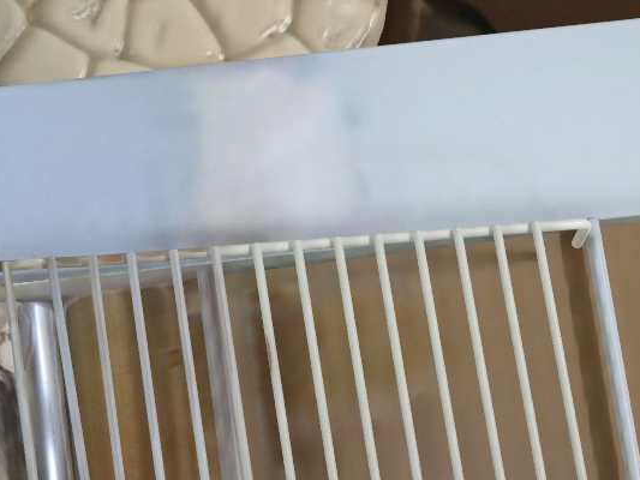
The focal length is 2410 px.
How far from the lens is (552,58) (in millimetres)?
1069

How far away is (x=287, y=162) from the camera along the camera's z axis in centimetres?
105.2

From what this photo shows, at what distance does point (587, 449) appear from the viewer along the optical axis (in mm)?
1038

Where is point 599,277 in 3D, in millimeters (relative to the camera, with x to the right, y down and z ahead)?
(121, 16, 1044)

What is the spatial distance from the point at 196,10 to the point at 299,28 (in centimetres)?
5.7

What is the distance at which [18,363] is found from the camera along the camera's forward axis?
0.948m

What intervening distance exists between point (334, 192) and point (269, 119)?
4.4 cm

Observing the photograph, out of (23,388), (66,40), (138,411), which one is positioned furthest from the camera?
(66,40)

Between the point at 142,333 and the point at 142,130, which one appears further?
the point at 142,130

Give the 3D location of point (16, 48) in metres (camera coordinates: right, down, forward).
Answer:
(-0.164, -0.103, 1.299)

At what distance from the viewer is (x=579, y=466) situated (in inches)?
38.47

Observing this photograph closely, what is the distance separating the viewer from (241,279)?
1053mm

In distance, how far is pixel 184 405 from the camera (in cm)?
103.8

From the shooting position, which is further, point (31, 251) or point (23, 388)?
point (31, 251)

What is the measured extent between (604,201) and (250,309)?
0.532 feet

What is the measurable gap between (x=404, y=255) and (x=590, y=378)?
0.098 metres

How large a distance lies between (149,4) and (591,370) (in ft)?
1.255

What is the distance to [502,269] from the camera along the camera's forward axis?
99.3cm

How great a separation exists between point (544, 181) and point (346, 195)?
87 millimetres

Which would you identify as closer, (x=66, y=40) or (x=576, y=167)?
(x=576, y=167)

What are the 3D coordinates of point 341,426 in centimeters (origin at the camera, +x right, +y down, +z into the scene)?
(0.9, 8.0, 103.8)

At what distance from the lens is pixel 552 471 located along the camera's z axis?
103.6 cm

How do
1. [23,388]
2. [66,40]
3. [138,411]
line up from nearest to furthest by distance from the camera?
[23,388]
[138,411]
[66,40]
